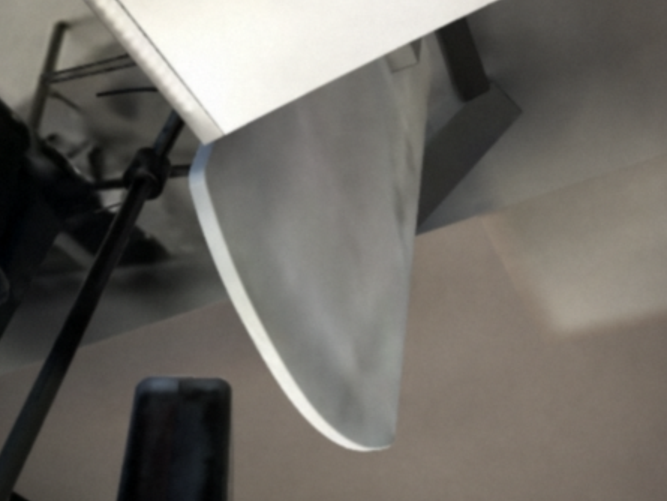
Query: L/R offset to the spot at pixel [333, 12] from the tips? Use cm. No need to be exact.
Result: Right by 4 centimeters.
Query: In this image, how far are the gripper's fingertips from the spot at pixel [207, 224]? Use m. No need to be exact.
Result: 0.24 meters.
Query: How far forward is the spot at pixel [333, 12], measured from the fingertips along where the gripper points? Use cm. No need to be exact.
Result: 21 centimeters.
